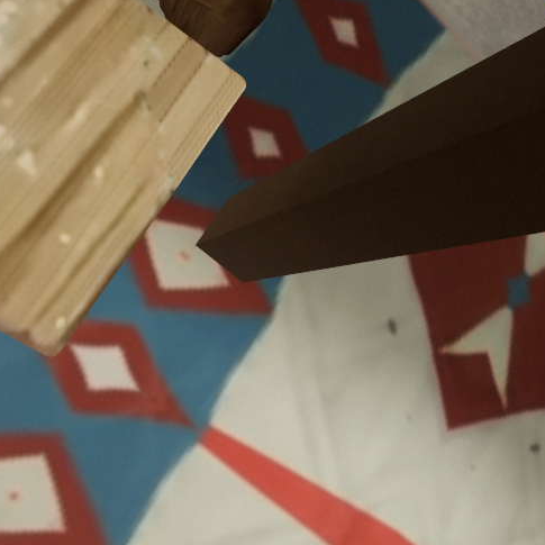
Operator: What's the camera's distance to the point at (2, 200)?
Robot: Approximately 16.0 cm.
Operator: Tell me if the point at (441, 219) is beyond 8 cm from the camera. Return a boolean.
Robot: True
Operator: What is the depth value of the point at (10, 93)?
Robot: Approximately 16.4 cm.
